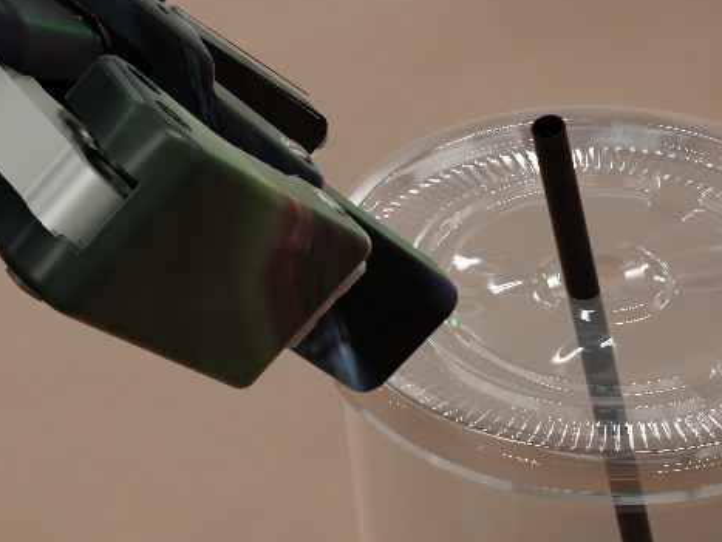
I need to know which is nearer the camera, the black straw at (585, 286) or the point at (331, 68). Answer in JSON.
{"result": "black straw at (585, 286)"}

Distance of the point at (240, 204) from the lens in mm? Answer in JSON.
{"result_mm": 466}

How far into the scene is the point at (322, 411), counting from the camera in mm? Answer in JSON.
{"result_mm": 845}

Can you measure the black straw at (585, 286) to the point at (322, 411) in mm? Answer in JSON.
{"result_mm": 215}

